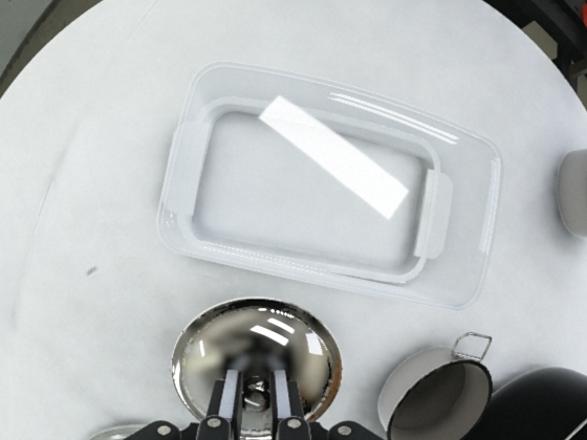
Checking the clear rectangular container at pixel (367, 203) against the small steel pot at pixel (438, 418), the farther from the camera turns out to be the small steel pot.
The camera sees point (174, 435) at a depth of 8.2 centimeters.
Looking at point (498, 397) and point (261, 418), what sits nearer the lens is point (261, 418).
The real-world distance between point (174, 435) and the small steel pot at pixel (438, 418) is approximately 22.9 centimeters.
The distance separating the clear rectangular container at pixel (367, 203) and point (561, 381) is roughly 25.1 centimeters.
